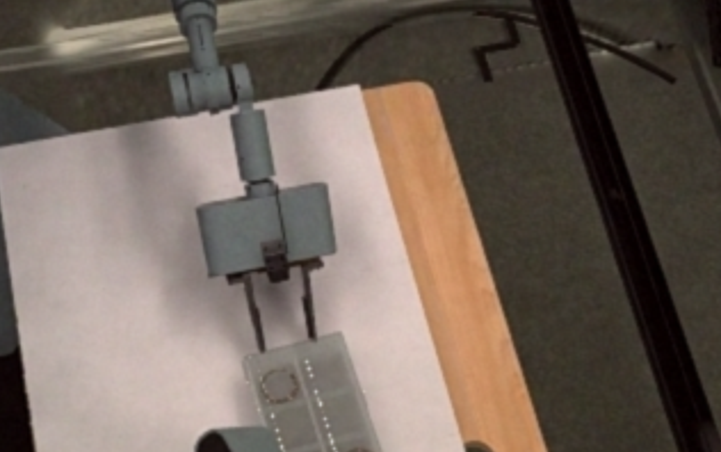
What's the depth to the spot at x=420, y=366 in feet? Digits only.
Answer: 6.1
Checking: how far is the spot at x=156, y=421 from my camera right now in feet? Digits only.
Answer: 5.9
How far would I have to move to get from the spot at x=156, y=421 to the spot at x=274, y=300 in a straight line in feet? Digits only.
Answer: 0.7
